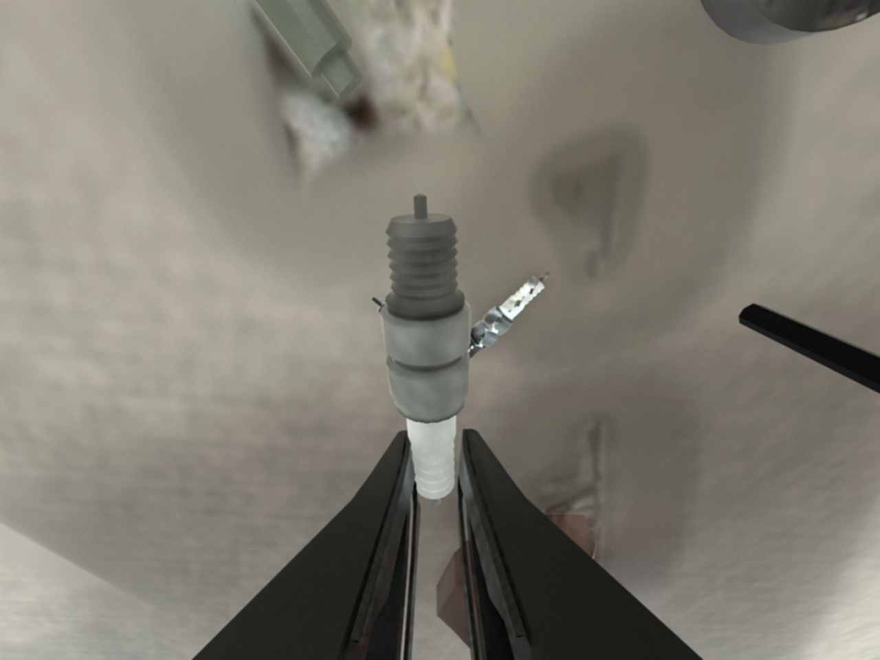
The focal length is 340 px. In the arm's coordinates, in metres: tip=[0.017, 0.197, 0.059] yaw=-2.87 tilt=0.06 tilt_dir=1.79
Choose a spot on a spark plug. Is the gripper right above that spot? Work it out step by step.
Spark plug: pixel (483, 339)
Where the gripper would land: (431, 270)
Offset right in the image ≈ 0.035 m
Offset up in the image ≈ -0.044 m
Image right, in the arm's axes = (cos(yaw), sin(yaw)) = (cos(-2.87), sin(-2.87)) = (-0.963, -0.268)
Image up, in the arm's axes = (-sin(yaw), cos(yaw)) = (0.268, -0.963)
Move = offset right × image right + offset up × image up = 0.035 × (-0.963, -0.268) + (-0.044) × (0.268, -0.963) = (-0.045, 0.033) m
New position = tip + move = (0.017, 0.197) + (-0.045, 0.033) = (-0.028, 0.230) m
Length of the move = √((-0.045)² + 0.033²) = 0.056 m
Lined up (within 0.02 m)? 0.056 ≥ 0.02, so no
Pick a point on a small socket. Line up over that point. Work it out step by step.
Small socket: pixel (332, 45)
Where the gripper would land: (431, 270)
Offset right in the image ≈ -0.041 m
Offset up in the image ≈ 0.114 m
Image right, in the arm's axes = (cos(yaw), sin(yaw)) = (cos(-2.87), sin(-2.87)) = (-0.963, -0.268)
Image up, in the arm's axes = (-sin(yaw), cos(yaw)) = (0.268, -0.963)
Move = offset right × image right + offset up × image up = -0.041 × (-0.963, -0.268) + 0.114 × (0.268, -0.963) = (0.070, -0.099) m
New position = tip + move = (0.017, 0.197) + (0.070, -0.099) = (0.087, 0.098) m
Length of the move = √(0.070² + (-0.099)²) = 0.121 m
Lined up to begin with (within 0.02 m)? 0.121 ≥ 0.02, so no
